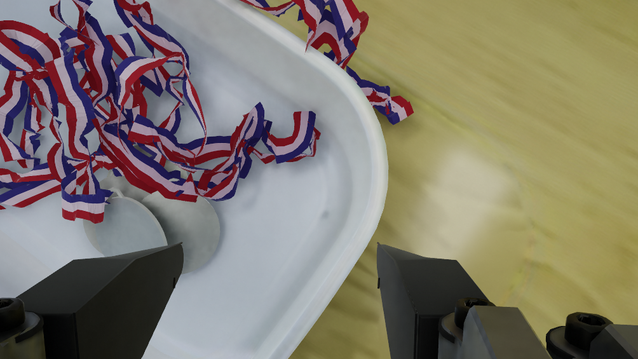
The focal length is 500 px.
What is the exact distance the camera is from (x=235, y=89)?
23.1 cm

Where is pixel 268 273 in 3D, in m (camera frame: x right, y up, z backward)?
(-0.023, -0.042, -0.225)

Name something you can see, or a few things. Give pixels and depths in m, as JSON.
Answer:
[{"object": "striped medal ribbon", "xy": [60, 82], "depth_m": 0.185}]

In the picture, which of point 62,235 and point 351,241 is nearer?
point 351,241

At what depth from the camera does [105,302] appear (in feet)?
0.27

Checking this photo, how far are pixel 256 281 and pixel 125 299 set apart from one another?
0.14 m

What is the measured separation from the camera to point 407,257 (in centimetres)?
10.3

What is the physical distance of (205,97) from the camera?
0.766ft

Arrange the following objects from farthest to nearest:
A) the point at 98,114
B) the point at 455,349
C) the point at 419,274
the point at 98,114
the point at 419,274
the point at 455,349

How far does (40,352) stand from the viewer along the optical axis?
6.7 centimetres

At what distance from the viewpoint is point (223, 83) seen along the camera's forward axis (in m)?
0.23

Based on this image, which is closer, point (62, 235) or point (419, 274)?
point (419, 274)

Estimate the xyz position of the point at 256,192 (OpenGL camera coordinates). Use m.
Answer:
(-0.028, -0.006, -0.228)

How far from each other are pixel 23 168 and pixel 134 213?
0.249 feet

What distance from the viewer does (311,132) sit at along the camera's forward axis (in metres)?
0.21

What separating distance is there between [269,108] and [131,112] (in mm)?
60

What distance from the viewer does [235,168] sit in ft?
0.67

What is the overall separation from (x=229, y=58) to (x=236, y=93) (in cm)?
1.7
